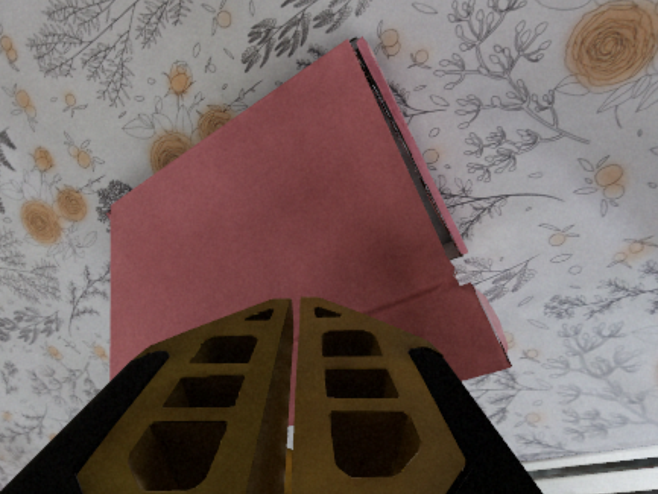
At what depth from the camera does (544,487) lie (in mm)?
285

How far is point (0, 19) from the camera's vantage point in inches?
8.87

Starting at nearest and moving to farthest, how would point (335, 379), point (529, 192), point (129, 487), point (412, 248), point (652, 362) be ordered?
point (129, 487) → point (335, 379) → point (412, 248) → point (529, 192) → point (652, 362)

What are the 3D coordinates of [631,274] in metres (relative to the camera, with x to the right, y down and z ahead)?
(0.177, 0.015, 0.213)

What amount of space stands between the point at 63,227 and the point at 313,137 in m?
0.249

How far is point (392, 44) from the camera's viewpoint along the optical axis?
0.190 metres

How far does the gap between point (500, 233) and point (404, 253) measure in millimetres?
116

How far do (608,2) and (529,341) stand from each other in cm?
19.4

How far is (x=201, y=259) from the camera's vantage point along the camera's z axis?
0.180m

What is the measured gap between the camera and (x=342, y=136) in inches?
6.15

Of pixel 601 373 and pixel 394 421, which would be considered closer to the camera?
pixel 394 421

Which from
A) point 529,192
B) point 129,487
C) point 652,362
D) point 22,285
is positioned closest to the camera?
point 129,487

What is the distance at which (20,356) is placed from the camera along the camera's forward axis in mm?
356

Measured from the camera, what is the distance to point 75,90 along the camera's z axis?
23.5cm

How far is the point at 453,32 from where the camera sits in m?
0.183

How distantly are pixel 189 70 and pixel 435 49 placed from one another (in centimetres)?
15.1

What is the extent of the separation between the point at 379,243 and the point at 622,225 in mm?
161

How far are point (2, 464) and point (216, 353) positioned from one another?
0.599 metres

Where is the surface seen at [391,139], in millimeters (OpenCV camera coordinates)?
(26, -46, 144)

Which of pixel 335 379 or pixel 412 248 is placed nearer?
pixel 335 379

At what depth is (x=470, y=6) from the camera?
17.7cm

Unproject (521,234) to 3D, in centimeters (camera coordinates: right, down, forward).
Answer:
(11.6, -0.9, 21.6)

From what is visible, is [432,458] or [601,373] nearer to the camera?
[432,458]
